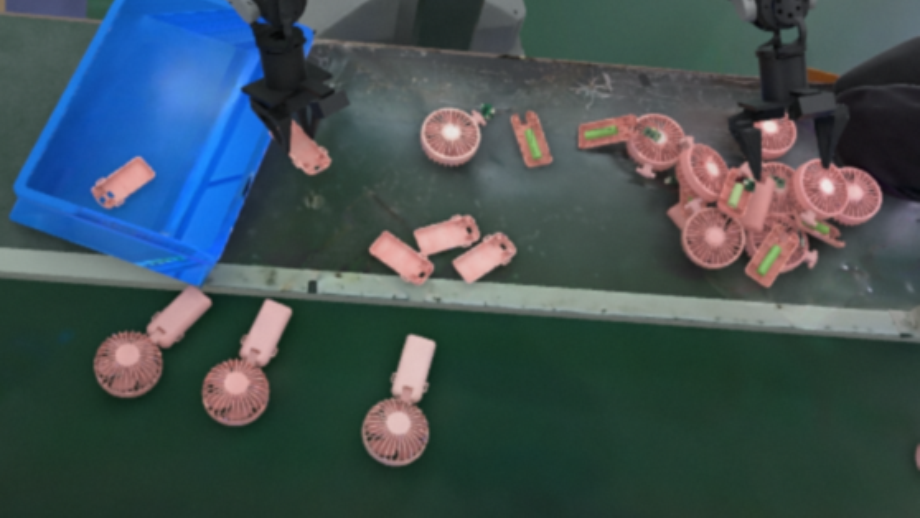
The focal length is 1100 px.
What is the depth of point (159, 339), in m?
1.510
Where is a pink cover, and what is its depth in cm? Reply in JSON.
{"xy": [305, 150], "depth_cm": 149.5}
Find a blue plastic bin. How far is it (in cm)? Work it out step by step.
Position in the image: (180, 35)
Edges: (67, 87), (258, 169)
Size in pixels = sqrt((258 - 67)^2 + (169 - 87)^2) = 208 px
Actual size ≈ 30.3 cm
Distance from the camera = focal length * actual size / size in pixels = 1100 * 30.3 / 208 = 160.2 cm
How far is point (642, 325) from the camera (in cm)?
160.6
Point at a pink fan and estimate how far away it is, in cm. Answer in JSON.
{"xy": [144, 352], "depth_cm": 147.3}
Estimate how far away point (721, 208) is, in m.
1.604
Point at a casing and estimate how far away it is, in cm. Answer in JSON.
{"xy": [622, 137], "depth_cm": 168.4}
